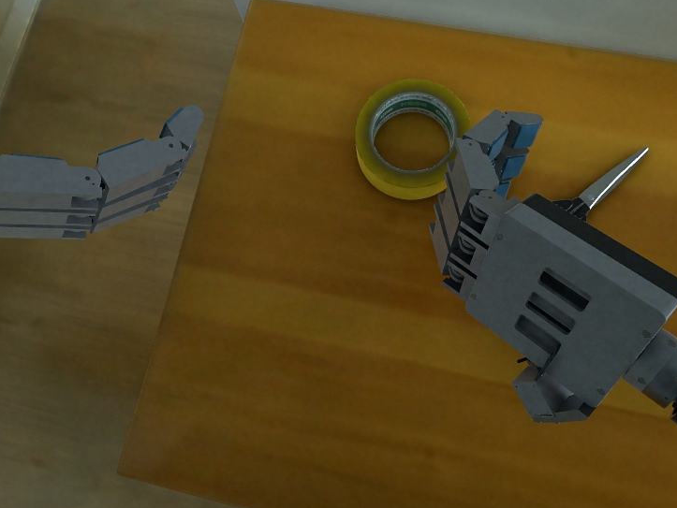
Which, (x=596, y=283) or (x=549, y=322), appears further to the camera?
(x=549, y=322)

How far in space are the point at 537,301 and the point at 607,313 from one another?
0.051 m

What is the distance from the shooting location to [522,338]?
405 mm

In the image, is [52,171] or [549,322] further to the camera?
[549,322]

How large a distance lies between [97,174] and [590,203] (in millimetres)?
422

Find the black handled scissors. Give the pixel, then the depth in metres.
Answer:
(613, 178), 0.528 metres

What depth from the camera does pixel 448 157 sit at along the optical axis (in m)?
0.514

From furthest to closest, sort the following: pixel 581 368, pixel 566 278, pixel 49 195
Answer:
pixel 581 368
pixel 566 278
pixel 49 195

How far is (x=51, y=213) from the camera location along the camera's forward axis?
35.8 cm

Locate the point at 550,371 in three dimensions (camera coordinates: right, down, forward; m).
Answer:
(0.150, 0.083, 0.400)

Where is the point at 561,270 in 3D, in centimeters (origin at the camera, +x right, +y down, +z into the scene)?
(14.0, 1.1, 35.4)

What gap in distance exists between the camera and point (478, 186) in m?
0.393

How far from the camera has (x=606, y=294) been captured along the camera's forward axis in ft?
1.108

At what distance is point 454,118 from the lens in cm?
52.1

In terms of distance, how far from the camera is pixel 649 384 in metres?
0.342

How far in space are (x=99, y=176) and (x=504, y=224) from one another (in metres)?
0.257

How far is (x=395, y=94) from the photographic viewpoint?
0.530 metres

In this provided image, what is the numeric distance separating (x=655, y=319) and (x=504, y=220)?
10.5cm
